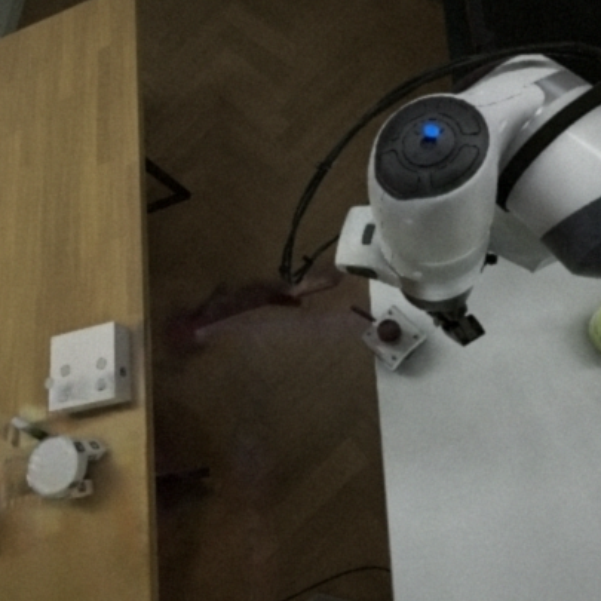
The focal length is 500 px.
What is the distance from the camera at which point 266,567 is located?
5.029 ft

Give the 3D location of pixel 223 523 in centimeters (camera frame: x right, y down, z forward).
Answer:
(-24.9, 69.4, 160.3)

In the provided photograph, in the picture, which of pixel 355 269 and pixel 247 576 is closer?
pixel 355 269

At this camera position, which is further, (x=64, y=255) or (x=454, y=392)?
(x=64, y=255)

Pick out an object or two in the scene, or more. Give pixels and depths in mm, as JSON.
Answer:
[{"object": "emergency stop button box", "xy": [391, 331], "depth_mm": 788}, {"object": "white box", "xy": [85, 385], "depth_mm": 1021}]

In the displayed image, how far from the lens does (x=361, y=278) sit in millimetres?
1705

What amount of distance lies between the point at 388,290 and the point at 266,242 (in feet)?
3.25

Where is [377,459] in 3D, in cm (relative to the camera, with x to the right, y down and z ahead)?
(22.3, 46.8, 153.3)

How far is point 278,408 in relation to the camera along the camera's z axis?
1.66 metres

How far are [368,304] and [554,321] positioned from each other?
34.02 inches

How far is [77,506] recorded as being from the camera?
1013mm

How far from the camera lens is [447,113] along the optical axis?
0.31 meters

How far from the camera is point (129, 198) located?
120.0 centimetres

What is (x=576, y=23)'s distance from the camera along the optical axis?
893 millimetres

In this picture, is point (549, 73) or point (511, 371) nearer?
point (549, 73)

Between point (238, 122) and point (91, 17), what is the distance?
711 millimetres

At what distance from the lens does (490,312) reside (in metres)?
0.86

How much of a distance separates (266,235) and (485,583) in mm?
1337
